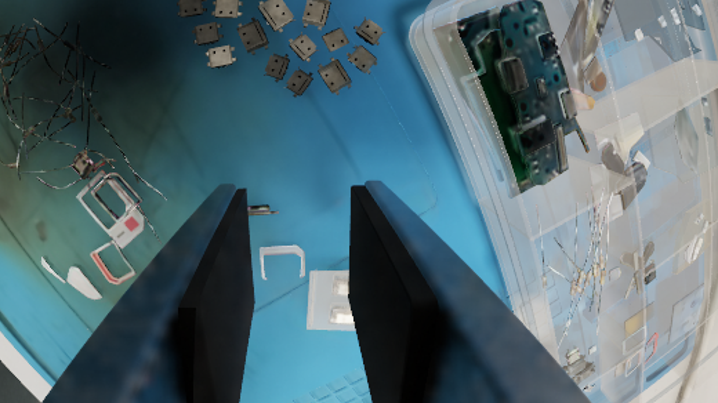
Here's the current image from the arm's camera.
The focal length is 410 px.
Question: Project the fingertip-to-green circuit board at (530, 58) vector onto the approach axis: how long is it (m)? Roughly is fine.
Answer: 0.01

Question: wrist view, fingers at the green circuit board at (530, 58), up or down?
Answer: up

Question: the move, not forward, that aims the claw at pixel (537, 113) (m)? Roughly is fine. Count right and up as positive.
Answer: [0.06, 0.03]

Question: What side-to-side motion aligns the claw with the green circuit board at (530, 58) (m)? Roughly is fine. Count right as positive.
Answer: 0.06

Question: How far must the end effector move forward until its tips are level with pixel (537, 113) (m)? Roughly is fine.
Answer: 0.01

